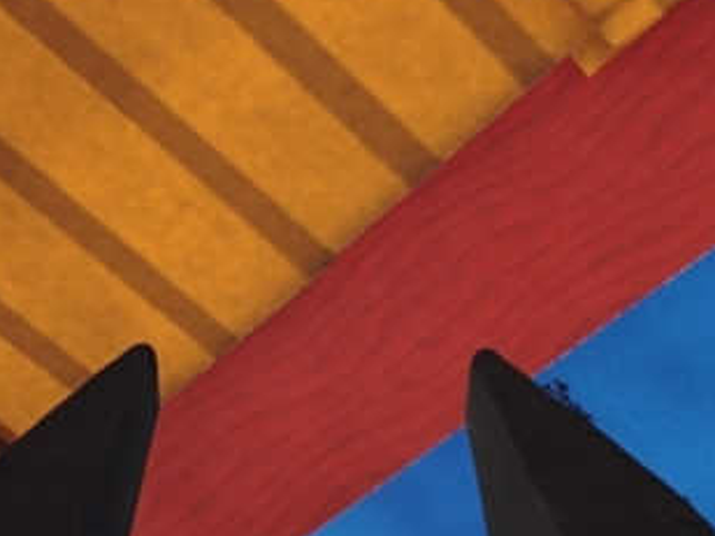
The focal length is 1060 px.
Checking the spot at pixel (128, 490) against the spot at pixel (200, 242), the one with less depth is the spot at pixel (128, 490).
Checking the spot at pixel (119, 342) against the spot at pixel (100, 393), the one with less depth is the spot at pixel (100, 393).
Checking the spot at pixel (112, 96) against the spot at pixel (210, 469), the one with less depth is the spot at pixel (112, 96).
